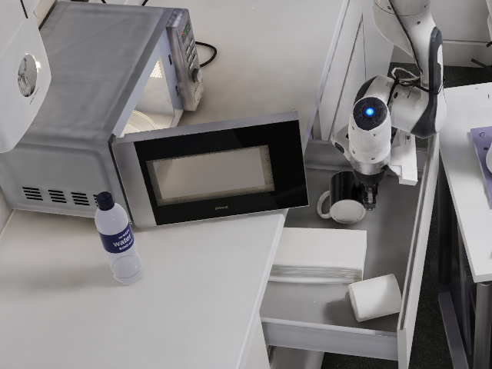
<question>I'm about to grab the water bottle at (114, 221). How wide is it? Reply in plain English.</question>
<answer>The water bottle at (114, 221) measures 0.2 ft across.</answer>
<question>Compute the norm of the vector from the white mug at (372, 296) to the water bottle at (114, 221). Reply in plain English.</question>
<answer>The segment joining the white mug at (372, 296) and the water bottle at (114, 221) has a length of 1.8 ft.</answer>
<question>Camera-to-white mug at (372, 296) range? Reply in plain English.</question>
<answer>Relative to the camera, the white mug at (372, 296) sits at a depth of 6.9 ft.</answer>
<question>From the camera's point of view, is the water bottle at (114, 221) or the black mug at (348, 201) farther away? Reply in plain English.</question>
<answer>Given the black mug at (348, 201) and the water bottle at (114, 221), the farther one from the lens is the black mug.</answer>
